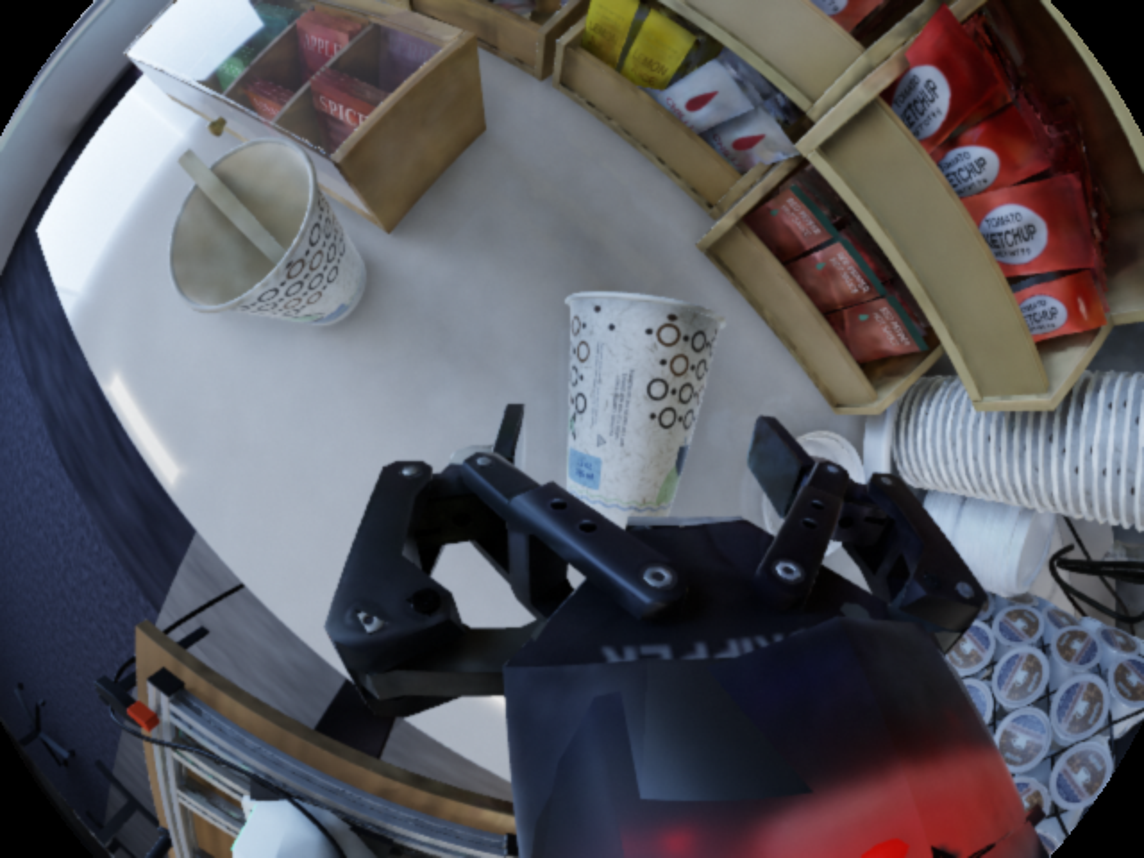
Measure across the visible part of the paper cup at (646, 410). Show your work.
Real size ≈ 6.7 cm
Endpoints: (568, 410), (698, 410)
Apparent size = 698 - 568 = 130 px
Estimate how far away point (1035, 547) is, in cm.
19.2
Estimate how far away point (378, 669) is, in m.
0.062
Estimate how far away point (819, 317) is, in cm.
24.0
